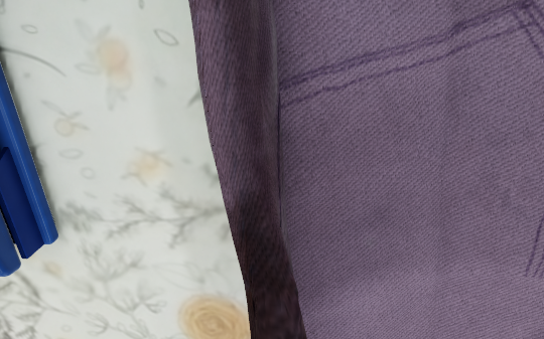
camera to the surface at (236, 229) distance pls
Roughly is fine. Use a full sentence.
The surface at (236, 229) sits 8 centimetres from the camera.
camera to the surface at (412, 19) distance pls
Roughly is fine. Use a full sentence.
The surface at (412, 19) sits 13 centimetres from the camera.
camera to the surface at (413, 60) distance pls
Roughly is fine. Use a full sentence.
The surface at (413, 60) sits 14 centimetres from the camera.
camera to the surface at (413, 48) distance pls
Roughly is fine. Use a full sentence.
The surface at (413, 48) sits 14 centimetres from the camera.
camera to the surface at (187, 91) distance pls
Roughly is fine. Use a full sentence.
The surface at (187, 91) sits 17 centimetres from the camera.
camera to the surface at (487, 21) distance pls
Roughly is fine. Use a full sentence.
The surface at (487, 21) sits 14 centimetres from the camera.
